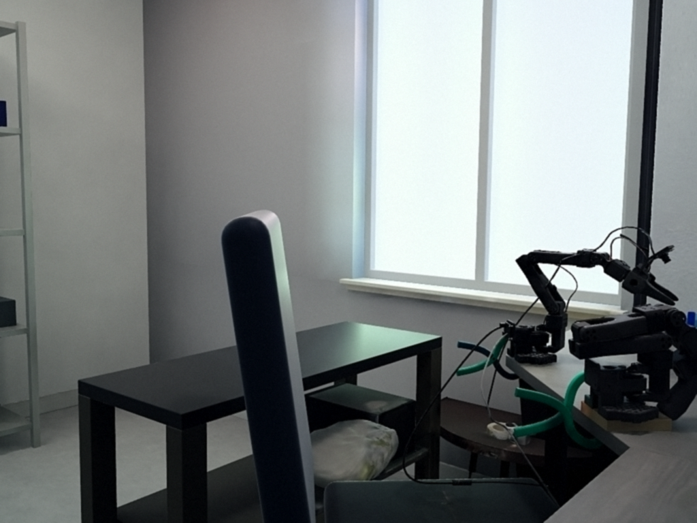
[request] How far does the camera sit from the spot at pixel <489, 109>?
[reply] Somewhere near 2.43 meters.
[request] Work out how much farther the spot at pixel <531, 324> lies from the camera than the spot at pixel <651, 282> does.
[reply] 0.95 meters.
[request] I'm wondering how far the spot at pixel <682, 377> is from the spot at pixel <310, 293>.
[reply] ~2.04 meters
